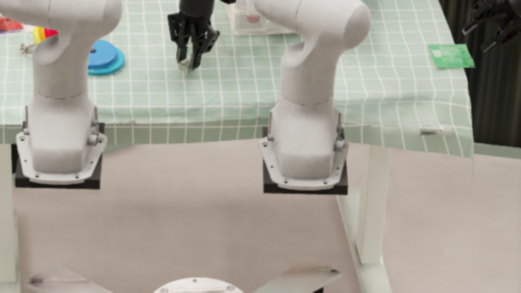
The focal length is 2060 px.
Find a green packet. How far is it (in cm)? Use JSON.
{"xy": [451, 52], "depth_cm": 461.3}
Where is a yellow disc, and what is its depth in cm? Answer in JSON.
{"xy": [36, 32], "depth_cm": 451.1}
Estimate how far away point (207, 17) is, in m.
4.428
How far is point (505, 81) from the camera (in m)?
5.393
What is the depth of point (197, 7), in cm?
440.6
